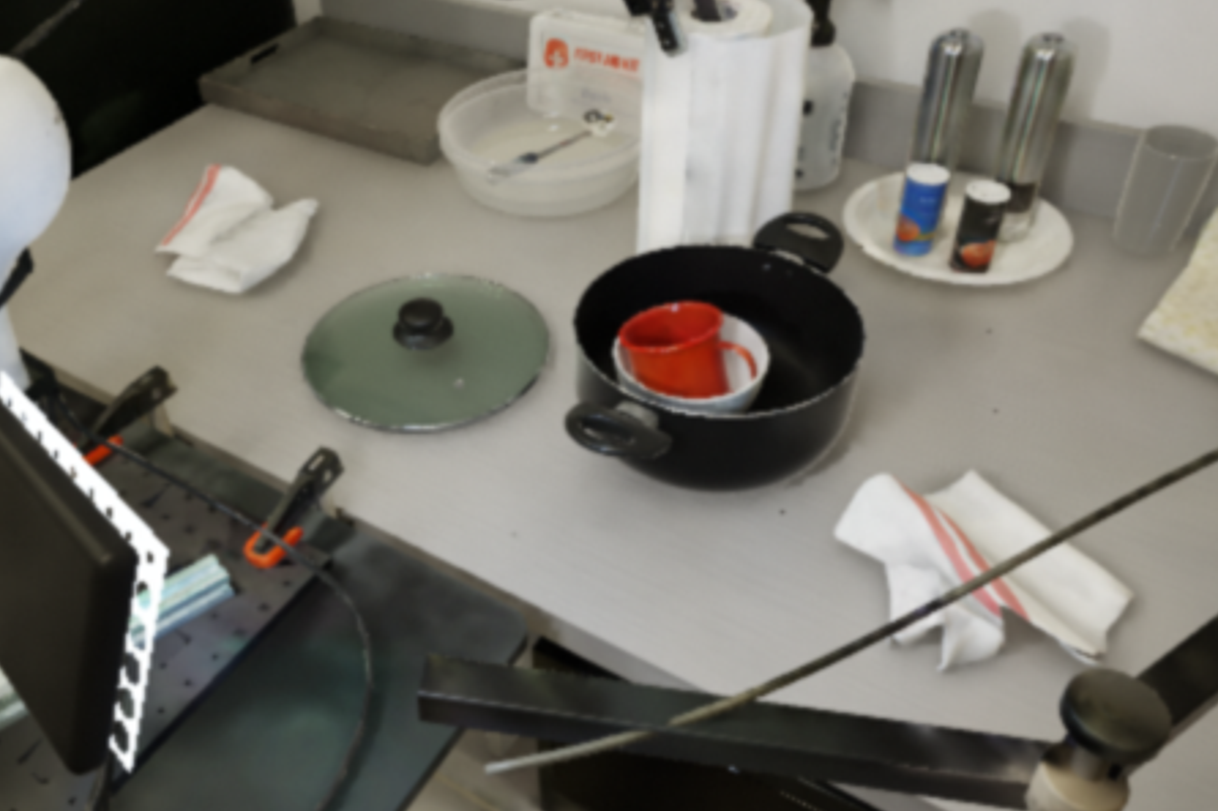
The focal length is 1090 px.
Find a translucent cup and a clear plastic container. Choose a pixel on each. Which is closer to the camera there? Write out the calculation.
Translucent cup: pixel (1172, 195), depth ≈ 108.2 cm
Clear plastic container: pixel (613, 178), depth ≈ 125.3 cm
Depths: 108.2 < 125.3
Closer to the camera: translucent cup
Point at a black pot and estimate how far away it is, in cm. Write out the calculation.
Position in the image: (785, 443)
Edge pixels: (576, 400), (865, 328)
Apparent span = √((865 − 576)² + (400 − 328)²) = 298 px
Real span ≈ 25.5 cm
Depth = focal length × real span / apparent span = 1090 × 25.5 / 298 = 93.3 cm
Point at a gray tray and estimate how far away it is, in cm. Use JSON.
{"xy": [309, 75], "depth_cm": 162.3}
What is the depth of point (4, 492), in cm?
35.9
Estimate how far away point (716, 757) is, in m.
0.44
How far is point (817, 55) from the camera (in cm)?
119.9
